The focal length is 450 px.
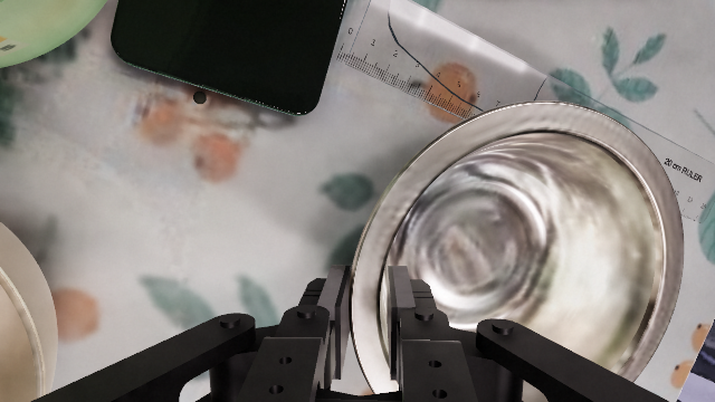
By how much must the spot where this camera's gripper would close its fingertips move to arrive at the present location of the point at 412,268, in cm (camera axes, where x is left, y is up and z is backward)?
(-2.1, 0.4, -4.4)

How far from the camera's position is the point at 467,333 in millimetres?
116

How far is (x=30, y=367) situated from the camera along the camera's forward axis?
157 mm

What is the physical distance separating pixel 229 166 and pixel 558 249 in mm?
150

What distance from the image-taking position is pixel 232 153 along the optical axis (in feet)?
0.570

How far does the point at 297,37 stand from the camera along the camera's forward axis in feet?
0.538

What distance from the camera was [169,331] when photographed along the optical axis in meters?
0.181

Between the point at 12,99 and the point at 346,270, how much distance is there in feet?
0.423

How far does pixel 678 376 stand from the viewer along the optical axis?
0.249 m

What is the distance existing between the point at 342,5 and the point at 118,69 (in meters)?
0.084

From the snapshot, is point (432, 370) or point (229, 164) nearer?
point (432, 370)

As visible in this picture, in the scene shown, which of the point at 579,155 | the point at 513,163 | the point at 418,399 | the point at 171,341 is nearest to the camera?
the point at 418,399

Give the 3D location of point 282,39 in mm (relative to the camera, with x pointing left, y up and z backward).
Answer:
(27, 59, -163)

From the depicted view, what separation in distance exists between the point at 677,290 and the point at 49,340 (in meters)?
0.219

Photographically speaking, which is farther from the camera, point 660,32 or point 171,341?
point 660,32

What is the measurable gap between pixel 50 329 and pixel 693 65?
0.923 ft

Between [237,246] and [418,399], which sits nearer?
[418,399]

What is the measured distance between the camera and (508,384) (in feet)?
0.340

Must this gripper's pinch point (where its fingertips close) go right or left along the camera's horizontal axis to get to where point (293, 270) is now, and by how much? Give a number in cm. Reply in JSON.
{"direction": "left", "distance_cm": 3.1}

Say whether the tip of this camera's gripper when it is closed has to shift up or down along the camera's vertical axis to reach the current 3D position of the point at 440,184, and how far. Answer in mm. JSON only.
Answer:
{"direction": "up", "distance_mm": 41}

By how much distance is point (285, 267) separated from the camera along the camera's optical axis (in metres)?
0.187

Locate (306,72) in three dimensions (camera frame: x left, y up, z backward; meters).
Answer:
(0.019, 0.048, -0.167)

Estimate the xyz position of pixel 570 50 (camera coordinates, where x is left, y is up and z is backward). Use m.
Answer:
(-0.094, 0.066, -0.198)

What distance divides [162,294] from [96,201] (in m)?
0.043

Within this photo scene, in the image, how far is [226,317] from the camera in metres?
0.110

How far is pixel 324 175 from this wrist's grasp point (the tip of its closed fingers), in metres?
0.056

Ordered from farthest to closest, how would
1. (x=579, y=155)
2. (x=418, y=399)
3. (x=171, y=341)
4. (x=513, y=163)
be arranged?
(x=513, y=163) > (x=579, y=155) > (x=171, y=341) > (x=418, y=399)
